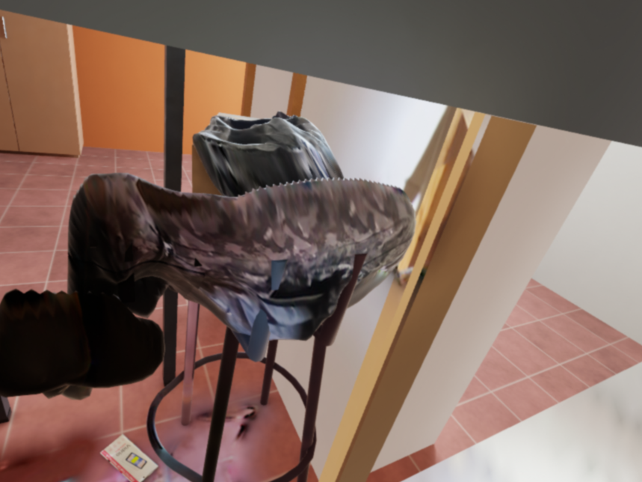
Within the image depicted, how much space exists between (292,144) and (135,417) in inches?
45.63

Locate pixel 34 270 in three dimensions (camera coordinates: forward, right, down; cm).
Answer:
(170.5, -147.4, 15.0)

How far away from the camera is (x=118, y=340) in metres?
0.411

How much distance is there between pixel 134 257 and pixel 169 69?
596 millimetres

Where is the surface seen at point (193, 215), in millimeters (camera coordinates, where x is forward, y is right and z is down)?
(401, -151, -30)

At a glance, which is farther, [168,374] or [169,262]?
[168,374]

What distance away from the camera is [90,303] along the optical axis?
0.376 m

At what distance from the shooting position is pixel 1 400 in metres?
1.016

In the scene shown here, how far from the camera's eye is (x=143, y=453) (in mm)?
1070

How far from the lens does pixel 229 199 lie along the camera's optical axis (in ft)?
1.341

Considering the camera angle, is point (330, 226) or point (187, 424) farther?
point (187, 424)

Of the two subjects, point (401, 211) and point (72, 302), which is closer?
point (72, 302)

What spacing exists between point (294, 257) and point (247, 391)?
1085mm

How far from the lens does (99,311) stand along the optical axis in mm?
385

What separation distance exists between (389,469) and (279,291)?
1.070 m

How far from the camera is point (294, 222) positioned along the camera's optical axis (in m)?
0.456

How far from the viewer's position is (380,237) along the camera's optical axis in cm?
54.8
